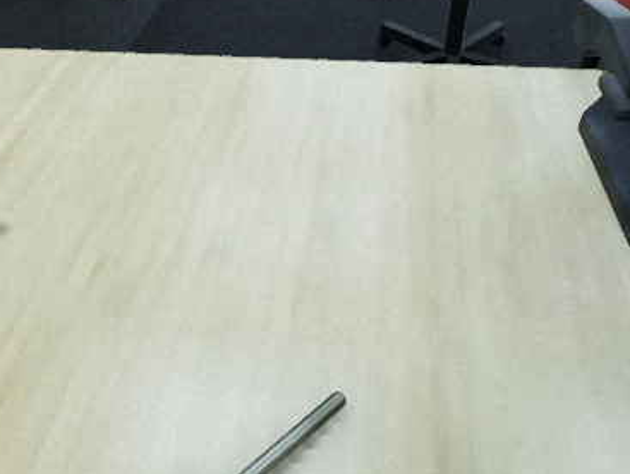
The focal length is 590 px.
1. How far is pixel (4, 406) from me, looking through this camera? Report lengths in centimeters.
Around 14.5 cm.
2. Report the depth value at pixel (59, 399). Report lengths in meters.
Around 0.146 m.
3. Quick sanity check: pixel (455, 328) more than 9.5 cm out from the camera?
Yes.
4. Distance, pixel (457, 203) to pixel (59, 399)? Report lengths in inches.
Around 5.2 in.
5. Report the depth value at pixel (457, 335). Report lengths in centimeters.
Around 15.6 cm.
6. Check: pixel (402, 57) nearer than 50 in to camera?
No.
